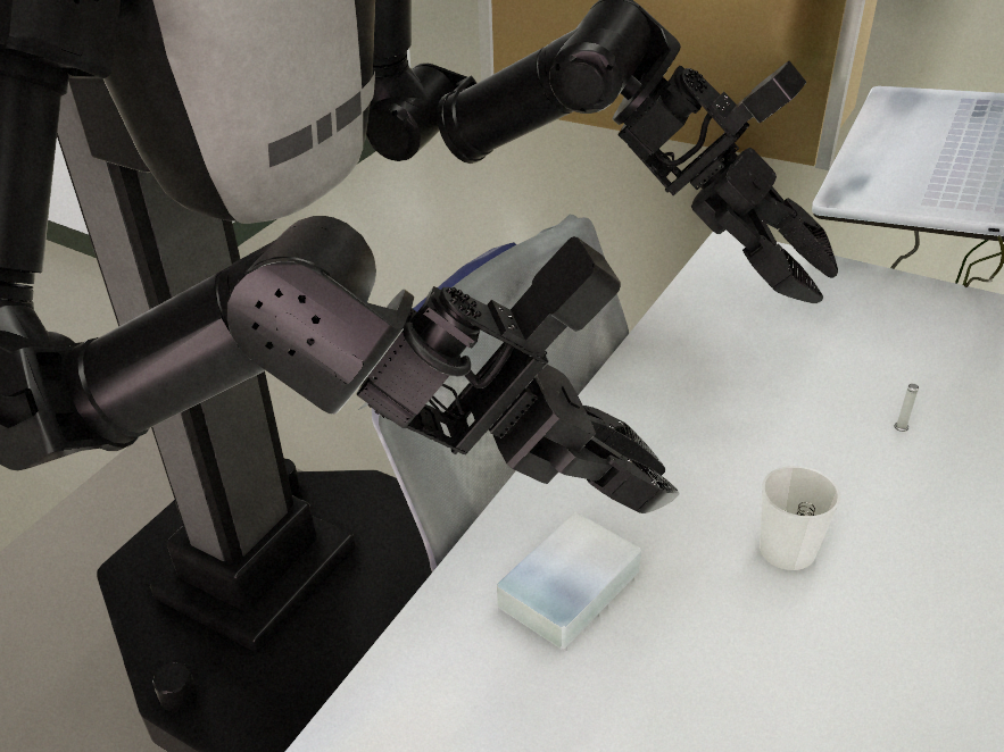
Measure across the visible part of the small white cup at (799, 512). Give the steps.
True span ≈ 9.8 cm
Endpoints: (797, 570), (802, 467)
Span in the image = √((802 − 797)² + (570 − 467)²) = 103 px
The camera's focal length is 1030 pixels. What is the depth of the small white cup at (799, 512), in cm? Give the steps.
Distance = focal length × true span ÷ span in the image = 1030 × 9.8 ÷ 103 = 98.0 cm
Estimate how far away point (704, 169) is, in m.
1.081
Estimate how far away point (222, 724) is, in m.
1.434
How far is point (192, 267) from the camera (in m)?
1.234
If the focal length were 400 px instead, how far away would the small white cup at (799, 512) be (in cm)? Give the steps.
Distance = focal length × true span ÷ span in the image = 400 × 9.8 ÷ 103 = 38.1 cm
